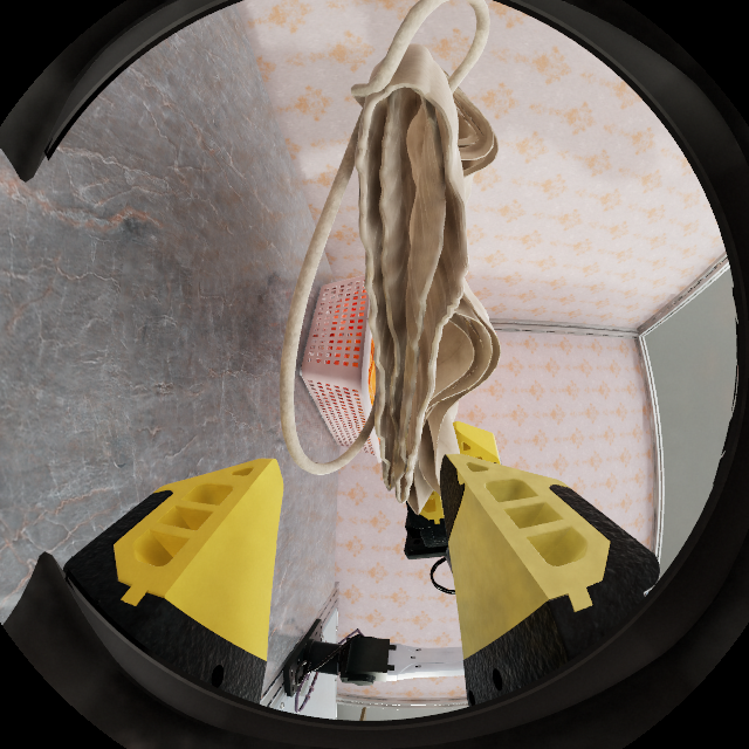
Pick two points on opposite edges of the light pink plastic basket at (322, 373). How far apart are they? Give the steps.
True span: about 31.4 cm
Edges: (335, 282), (335, 439)
Apparent span = 439 - 282 = 157 px
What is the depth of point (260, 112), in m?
0.242
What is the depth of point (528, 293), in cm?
71.0
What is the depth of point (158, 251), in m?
0.154
